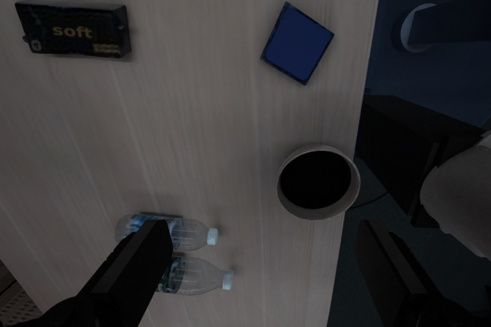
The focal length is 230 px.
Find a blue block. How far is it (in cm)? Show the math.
Position in the image: (291, 49)
Edges: (272, 30), (321, 58)
Span in the image = √((321 − 272)² + (58 − 30)²) = 56 px
True span ≈ 6.6 cm
Depth = focal length × true span / span in the image = 230 × 6.6 / 56 = 27.1 cm
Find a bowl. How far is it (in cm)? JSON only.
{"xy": [308, 193], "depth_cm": 35.7}
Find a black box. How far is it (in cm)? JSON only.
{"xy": [60, 35], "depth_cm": 27.2}
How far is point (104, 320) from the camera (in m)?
0.066
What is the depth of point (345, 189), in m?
0.352
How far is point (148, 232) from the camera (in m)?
0.091
